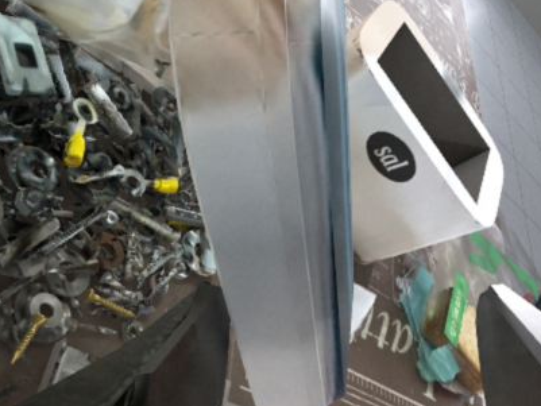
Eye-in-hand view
Prompt: Could you figure out which of the spot at pixel x=213, y=301 and the washer located at x=33, y=305 is farther away?
Response: the washer located at x=33, y=305

Prompt: I want the one farther from the camera, the spot at pixel x=319, y=10 or the spot at pixel x=379, y=104.
Response: the spot at pixel x=379, y=104

Prompt: Estimate the real-world distance between the spot at pixel x=379, y=104 and the washer located at x=33, y=305.
Response: ~0.214 metres

Prompt: the spot at pixel x=336, y=76 vs the spot at pixel x=38, y=127, which is further away
Response: the spot at pixel x=38, y=127

Prompt: How far from the camera would you say the spot at pixel x=149, y=7 is?
Response: ~0.331 metres

Prompt: I want to know how far the spot at pixel x=319, y=10 is from the spot at pixel x=336, y=76.
Response: ~0.019 metres

Prompt: Estimate depth: the spot at pixel x=74, y=350.
Response: ~0.291 metres

